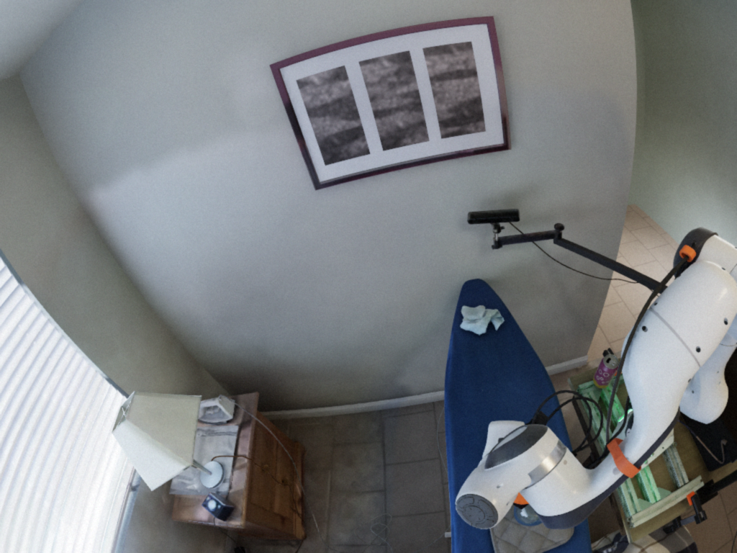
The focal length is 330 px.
[request] What depth does the camera see the table lamp near (x=160, y=435) at? Spell it out.
[reply] Seven hundred ninety-six millimetres.
[request] Depth to the alarm clock near (x=215, y=507), please. Spell it out.
[reply] Nine hundred thirty-three millimetres.
[request] Distance from camera to the cloth near (x=476, y=318): does it exceed 2600 millimetres? (Y/N)
[reply] N.
[request] Would you say pixel (x=491, y=430) or the purple soda can near (x=603, y=369) is farther from the camera?
[reply] The purple soda can near (x=603, y=369).
[request] Which object has the greater depth, pixel (x=170, y=99) or pixel (x=368, y=457)?
[reply] Pixel (x=368, y=457).
